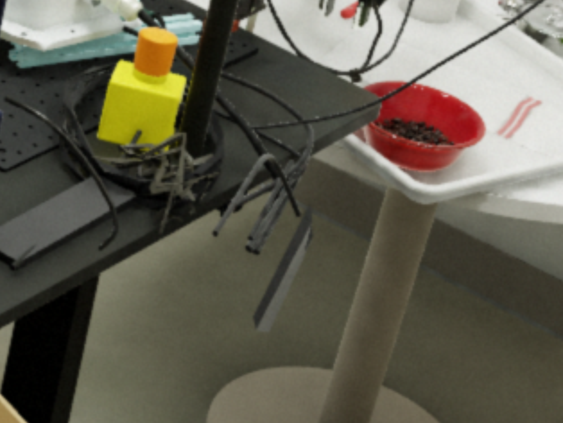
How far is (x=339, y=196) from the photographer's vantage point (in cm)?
424.5

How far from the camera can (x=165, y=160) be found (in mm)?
2380

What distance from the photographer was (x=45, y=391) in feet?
9.689

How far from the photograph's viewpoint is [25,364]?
295.4cm

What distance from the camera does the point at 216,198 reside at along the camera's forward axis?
2418 millimetres

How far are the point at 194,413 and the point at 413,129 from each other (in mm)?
866

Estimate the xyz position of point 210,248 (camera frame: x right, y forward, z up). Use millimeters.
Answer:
(-119, 4107, -62)

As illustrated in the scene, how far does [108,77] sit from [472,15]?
92.7 centimetres

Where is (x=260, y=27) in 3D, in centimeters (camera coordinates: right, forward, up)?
(-2.7, 317.0, 23.8)

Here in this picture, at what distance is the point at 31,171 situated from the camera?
7.780 feet

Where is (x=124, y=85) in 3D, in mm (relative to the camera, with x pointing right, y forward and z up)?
(-156, 2429, 126)

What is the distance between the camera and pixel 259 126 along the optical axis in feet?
8.073

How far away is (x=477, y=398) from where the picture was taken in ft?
12.798

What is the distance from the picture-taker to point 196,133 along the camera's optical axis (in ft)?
8.011
